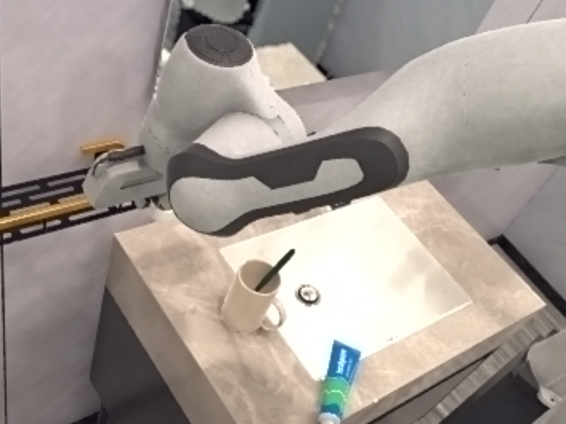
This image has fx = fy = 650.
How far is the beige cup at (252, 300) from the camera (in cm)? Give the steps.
Actual size ≈ 12.5 cm
Opposite edges: (250, 260), (255, 330)
Apparent size = √((255 - 250)² + (330 - 260)²) = 70 px
Depth = focal length × actual size / apparent size = 650 × 12.5 / 70 = 116.1 cm
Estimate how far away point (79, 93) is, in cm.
89.5
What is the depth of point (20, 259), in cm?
109.6
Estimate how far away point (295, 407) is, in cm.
107.0
